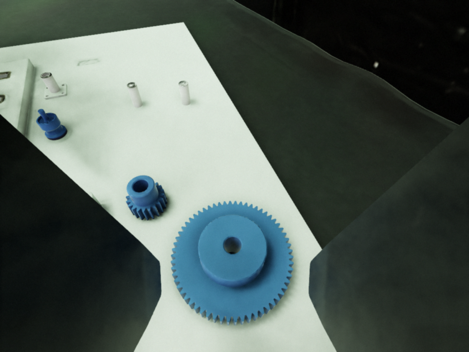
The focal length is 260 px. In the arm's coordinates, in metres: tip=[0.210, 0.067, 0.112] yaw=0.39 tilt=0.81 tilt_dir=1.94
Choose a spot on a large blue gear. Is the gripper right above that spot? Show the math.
Large blue gear: pixel (215, 287)
Going straight down, the gripper lands at: (232, 304)
Gap right in the picture ≈ -0.008 m
Gap up in the picture ≈ 0.008 m
Picture right, in the arm's axes = (cos(yaw), sin(yaw)) = (cos(0.39), sin(0.39)) = (0.925, 0.380)
Picture up, in the arm's axes = (-sin(yaw), cos(yaw)) = (-0.380, 0.925)
Move = gap right * picture right + gap up * picture up = -0.008 * (0.925, 0.380) + 0.008 * (-0.380, 0.925) = (-0.010, 0.004) m
New position = tip + move = (0.210, 0.067) + (-0.010, 0.004) = (0.200, 0.071) m
Distance to move = sqrt((-0.010)^2 + 0.004^2) = 0.011 m
Lined up (within 0.02 m)? 0.011 < 0.02, so yes
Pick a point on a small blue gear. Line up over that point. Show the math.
Small blue gear: pixel (147, 201)
Going straight down, the gripper lands at: (232, 304)
Gap right in the picture ≈ -0.048 m
Gap up in the picture ≈ 0.051 m
Picture right, in the arm's axes = (cos(yaw), sin(yaw)) = (cos(0.39), sin(0.39)) = (0.925, 0.380)
Picture up, in the arm's axes = (-sin(yaw), cos(yaw)) = (-0.380, 0.925)
Move = gap right * picture right + gap up * picture up = -0.048 * (0.925, 0.380) + 0.051 * (-0.380, 0.925) = (-0.064, 0.029) m
New position = tip + move = (0.210, 0.067) + (-0.064, 0.029) = (0.146, 0.096) m
Distance to move = sqrt((-0.064)^2 + 0.029^2) = 0.070 m
Lined up before the move (within 0.02 m)? 0.070 >= 0.02, so no
